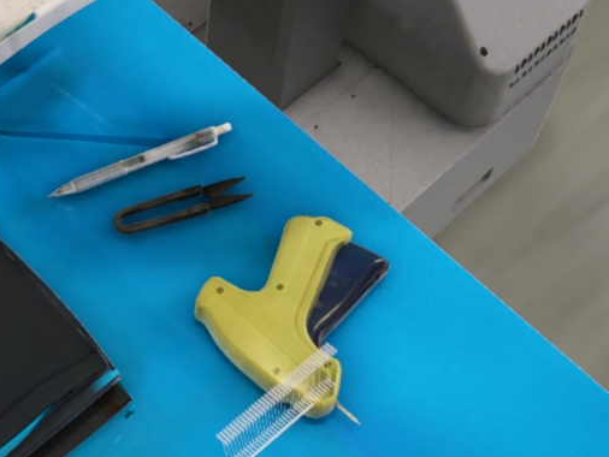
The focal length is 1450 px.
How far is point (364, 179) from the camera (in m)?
1.662
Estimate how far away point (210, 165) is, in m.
1.064
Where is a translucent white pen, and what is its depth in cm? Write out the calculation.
Position in the image: (170, 152)
Endpoints: (52, 197), (230, 129)
Span in the image = sqrt((230 - 52)^2 + (197 - 129)^2) = 191 px
Actual span ≈ 14.3 cm
Depth = focal length * actual span / span in the image = 1450 * 14.3 / 191 = 108.6 cm
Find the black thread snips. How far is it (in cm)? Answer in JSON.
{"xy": [208, 193], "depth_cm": 104.6}
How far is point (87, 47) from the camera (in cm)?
111.2
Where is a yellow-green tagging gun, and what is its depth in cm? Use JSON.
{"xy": [336, 269], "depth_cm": 100.5}
